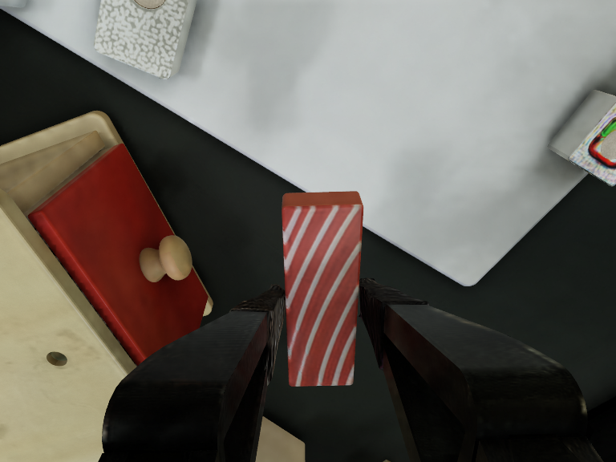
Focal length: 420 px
Operator: Find the distance between the spot at pixel <485, 208> and the camera.
Options: 11 inches | 15 inches
Robot: 11 inches
Operator: Find the distance between the salmon slice at pixel <314, 238> and the camera.
Options: 3 inches | 5 inches
Robot: 5 inches
Operator: Find the distance between the spot at pixel <507, 366> and the camera.
Robot: 3 inches
Operator: Find the distance between the spot at pixel <120, 147> and the camera.
Options: 3 inches | 9 inches | 5 inches
Robot: 9 inches
Operator: Find the distance between the spot at pixel <131, 452> and the camera.
Options: 1 inch | 3 inches
Robot: 3 inches
